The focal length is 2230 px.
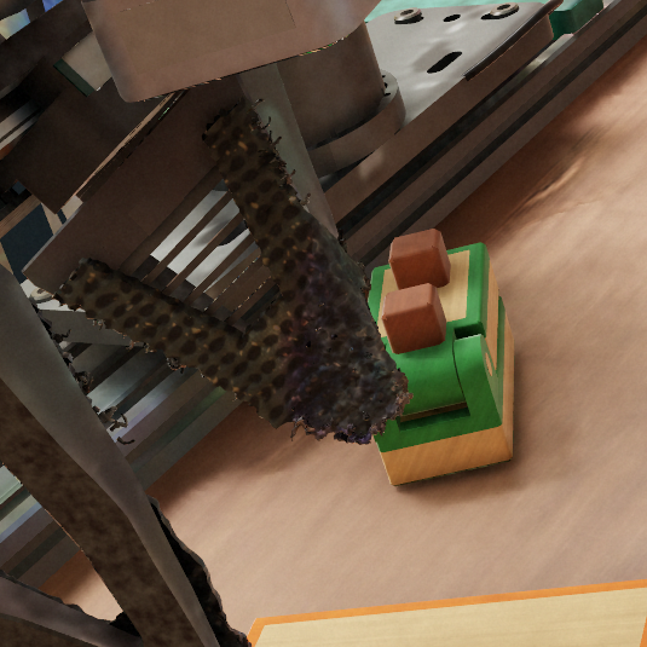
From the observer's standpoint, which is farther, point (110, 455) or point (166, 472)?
point (166, 472)

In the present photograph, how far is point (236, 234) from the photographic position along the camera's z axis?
0.623 m

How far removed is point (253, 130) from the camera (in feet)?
1.403

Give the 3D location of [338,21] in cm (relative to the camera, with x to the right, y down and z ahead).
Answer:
(0.2, -4.5, 33.4)

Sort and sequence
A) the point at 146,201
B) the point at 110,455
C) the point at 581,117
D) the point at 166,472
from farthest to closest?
the point at 581,117, the point at 166,472, the point at 146,201, the point at 110,455

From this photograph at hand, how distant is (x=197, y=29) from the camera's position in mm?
338

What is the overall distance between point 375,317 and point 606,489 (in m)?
0.080

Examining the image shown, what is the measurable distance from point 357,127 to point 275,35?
0.991 feet

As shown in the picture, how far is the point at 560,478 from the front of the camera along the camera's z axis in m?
0.535

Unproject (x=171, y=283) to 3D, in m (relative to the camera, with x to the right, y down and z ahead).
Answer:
(-0.031, -0.008, 0.448)

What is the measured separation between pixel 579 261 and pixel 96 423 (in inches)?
12.35

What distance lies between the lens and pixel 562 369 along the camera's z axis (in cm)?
58.3

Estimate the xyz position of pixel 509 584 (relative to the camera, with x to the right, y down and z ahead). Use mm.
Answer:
(42, 59, 501)

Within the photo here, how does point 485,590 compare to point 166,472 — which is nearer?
point 485,590

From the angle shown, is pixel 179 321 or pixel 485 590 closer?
pixel 179 321

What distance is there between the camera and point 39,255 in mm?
456

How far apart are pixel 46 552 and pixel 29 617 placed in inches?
8.04

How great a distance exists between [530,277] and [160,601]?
30.6 cm

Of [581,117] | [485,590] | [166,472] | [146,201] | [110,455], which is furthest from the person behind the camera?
[581,117]

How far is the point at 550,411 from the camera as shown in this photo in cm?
56.5

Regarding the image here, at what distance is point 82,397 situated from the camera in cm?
34.3

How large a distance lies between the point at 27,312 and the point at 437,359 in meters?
0.215

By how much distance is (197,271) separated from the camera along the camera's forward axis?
1.971 ft
